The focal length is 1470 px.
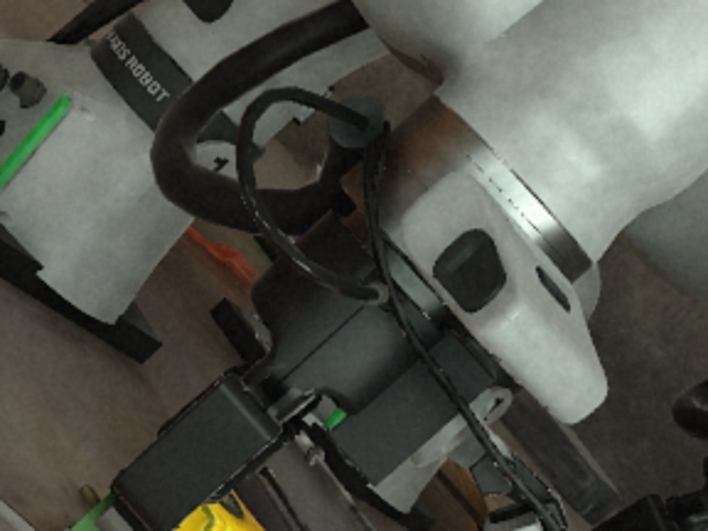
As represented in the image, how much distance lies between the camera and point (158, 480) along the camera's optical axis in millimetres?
501

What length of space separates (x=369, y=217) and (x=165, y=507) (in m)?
0.124

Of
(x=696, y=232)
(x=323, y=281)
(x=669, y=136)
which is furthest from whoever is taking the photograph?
(x=696, y=232)

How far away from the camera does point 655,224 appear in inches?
46.20

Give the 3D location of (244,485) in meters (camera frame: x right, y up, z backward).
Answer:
(-0.061, -0.123, -0.817)

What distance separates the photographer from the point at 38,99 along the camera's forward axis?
84.5 centimetres

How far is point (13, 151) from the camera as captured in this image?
833 millimetres

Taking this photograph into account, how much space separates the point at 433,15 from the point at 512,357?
0.448 ft

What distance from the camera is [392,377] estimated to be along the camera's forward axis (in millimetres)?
536

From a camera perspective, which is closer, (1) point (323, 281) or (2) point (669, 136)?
(1) point (323, 281)

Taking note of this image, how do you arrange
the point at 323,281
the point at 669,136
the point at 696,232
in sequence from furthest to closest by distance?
1. the point at 696,232
2. the point at 669,136
3. the point at 323,281

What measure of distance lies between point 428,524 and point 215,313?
0.257 meters

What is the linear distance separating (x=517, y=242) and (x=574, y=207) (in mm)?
27

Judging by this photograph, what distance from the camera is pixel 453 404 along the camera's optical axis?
21.08 inches

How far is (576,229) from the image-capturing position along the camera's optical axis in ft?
1.728

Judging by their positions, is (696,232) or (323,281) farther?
(696,232)

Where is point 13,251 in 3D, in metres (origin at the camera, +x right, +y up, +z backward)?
(-0.191, 0.008, -0.812)

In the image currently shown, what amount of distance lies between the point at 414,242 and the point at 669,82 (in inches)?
3.99

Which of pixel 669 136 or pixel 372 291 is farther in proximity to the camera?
pixel 669 136

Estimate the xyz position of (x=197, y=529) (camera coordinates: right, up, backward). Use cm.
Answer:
(-7.2, -12.3, -67.6)

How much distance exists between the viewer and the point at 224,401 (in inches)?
19.60

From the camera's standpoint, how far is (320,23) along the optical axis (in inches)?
28.83

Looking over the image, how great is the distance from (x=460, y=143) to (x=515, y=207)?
0.097ft
